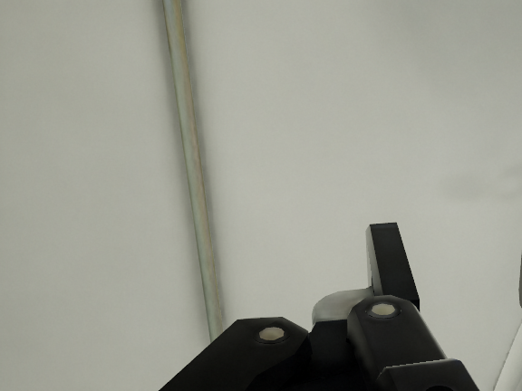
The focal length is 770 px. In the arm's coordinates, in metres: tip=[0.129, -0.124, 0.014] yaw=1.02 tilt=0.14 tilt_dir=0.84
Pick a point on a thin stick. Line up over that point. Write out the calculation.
Thin stick: pixel (216, 318)
Going straight down, the gripper lands at: (375, 143)
Error right in the picture ≈ -0.055 m
Error up in the picture ≈ -0.055 m
Picture right, in the arm's axes = (cos(yaw), sin(yaw)) = (cos(1.02), sin(1.02)) = (0.523, 0.852)
Picture up, in the arm's axes = (-sin(yaw), cos(yaw)) = (-0.852, 0.523)
Move = error right × picture right + error up × picture up = -0.055 × (0.523, 0.852) + (-0.055) × (-0.852, 0.523) = (0.018, -0.076) m
Goal = tip + move = (0.129, -0.124) + (0.018, -0.076) = (0.147, -0.200) m
Length of the move = √(0.018² + (-0.076)²) = 0.078 m
Lined up to begin with (within 0.02 m)? 0.078 ≥ 0.02, so no
